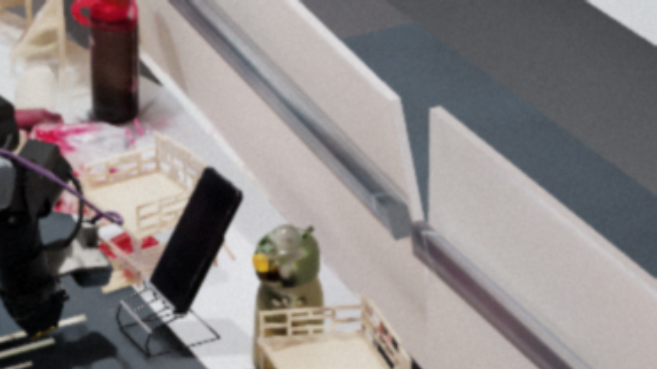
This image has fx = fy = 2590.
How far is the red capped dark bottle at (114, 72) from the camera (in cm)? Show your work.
Real span ≈ 6.5 cm
Endpoints: (90, 72), (139, 72)
Apparent span = 139 − 90 = 49 px
Depth = focal length × real span ÷ apparent span = 2590 × 6.5 ÷ 49 = 343.6 cm
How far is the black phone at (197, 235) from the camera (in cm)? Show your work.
Real span ≈ 15.8 cm
Endpoints: (166, 299), (226, 178)
Apparent span = √((226 − 166)² + (299 − 178)²) = 135 px
Depth = focal length × real span ÷ apparent span = 2590 × 15.8 ÷ 135 = 303.1 cm
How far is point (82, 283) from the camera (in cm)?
294.6
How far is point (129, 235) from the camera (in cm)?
309.3
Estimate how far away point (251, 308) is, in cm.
307.0
